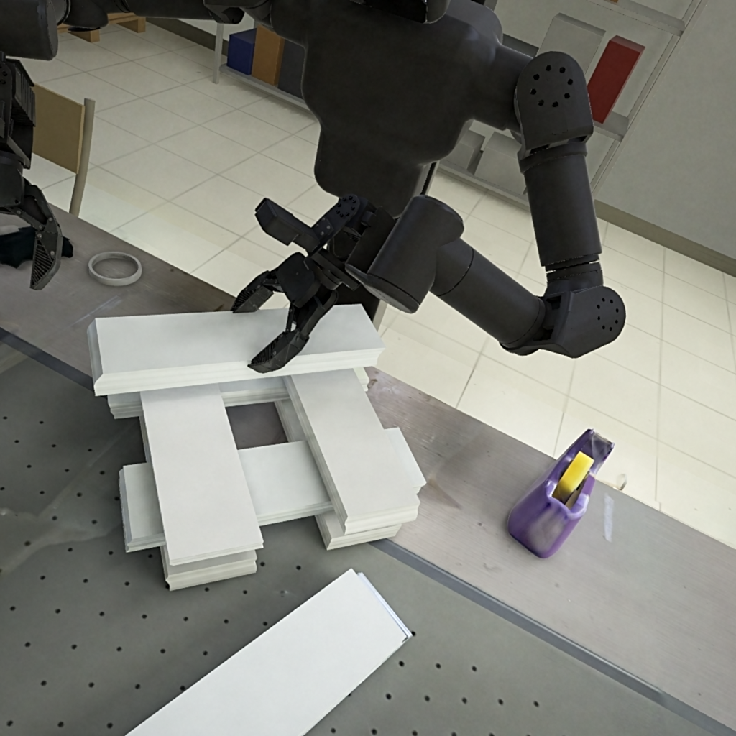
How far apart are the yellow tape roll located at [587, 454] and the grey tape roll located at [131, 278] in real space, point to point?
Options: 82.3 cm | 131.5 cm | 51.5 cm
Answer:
82.3 cm
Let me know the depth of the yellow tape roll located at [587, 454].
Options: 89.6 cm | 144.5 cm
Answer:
89.6 cm
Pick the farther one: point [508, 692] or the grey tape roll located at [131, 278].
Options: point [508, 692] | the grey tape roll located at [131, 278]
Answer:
the grey tape roll located at [131, 278]
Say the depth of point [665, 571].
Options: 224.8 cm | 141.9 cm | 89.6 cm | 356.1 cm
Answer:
89.6 cm
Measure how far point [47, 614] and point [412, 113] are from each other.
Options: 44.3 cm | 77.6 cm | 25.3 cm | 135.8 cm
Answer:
77.6 cm
